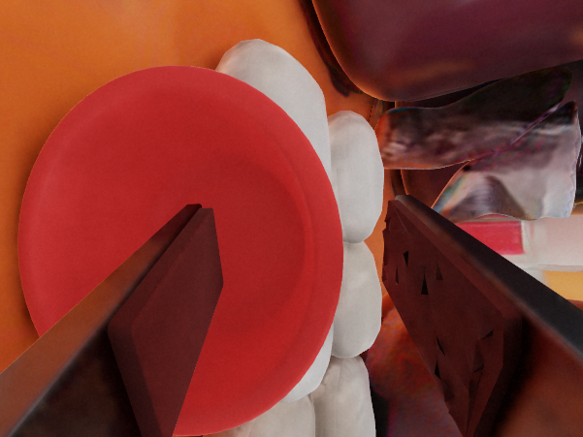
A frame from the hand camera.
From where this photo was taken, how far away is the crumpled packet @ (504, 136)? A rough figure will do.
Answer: 28 cm
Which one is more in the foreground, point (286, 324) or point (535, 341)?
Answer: Point (535, 341)
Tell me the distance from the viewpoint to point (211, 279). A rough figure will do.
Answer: 7 cm
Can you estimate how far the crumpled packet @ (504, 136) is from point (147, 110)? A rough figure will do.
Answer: 29 cm
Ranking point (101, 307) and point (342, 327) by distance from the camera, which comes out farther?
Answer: Point (342, 327)
